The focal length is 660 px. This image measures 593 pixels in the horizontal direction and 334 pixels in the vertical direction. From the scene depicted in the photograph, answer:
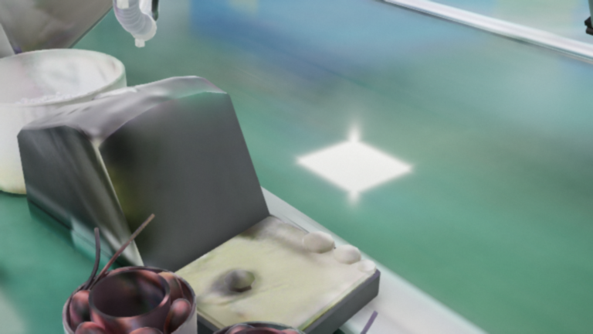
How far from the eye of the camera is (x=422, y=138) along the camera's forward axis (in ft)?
1.448

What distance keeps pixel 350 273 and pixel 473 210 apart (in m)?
0.115

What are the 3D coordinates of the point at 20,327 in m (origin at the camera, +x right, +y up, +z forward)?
(-0.110, -0.064, 0.262)

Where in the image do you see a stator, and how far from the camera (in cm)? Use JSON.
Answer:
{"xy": [113, 294], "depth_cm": 23.7}

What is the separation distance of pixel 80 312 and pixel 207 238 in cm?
7.6

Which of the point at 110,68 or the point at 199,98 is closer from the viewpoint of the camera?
the point at 199,98

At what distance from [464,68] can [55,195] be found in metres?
0.390

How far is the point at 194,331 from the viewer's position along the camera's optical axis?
23.0cm

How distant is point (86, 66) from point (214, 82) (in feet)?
0.444

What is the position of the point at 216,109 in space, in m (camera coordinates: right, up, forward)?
(-0.036, 0.026, 0.296)

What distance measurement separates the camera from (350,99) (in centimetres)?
49.8

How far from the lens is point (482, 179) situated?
1.291ft

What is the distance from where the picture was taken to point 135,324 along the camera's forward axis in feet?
0.707

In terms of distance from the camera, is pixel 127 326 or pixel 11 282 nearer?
pixel 127 326

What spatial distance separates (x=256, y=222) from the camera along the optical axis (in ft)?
1.017

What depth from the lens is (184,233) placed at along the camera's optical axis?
0.922 feet

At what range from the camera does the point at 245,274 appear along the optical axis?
26.8 cm

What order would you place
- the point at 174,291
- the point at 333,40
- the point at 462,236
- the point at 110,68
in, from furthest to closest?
the point at 333,40 → the point at 110,68 → the point at 462,236 → the point at 174,291
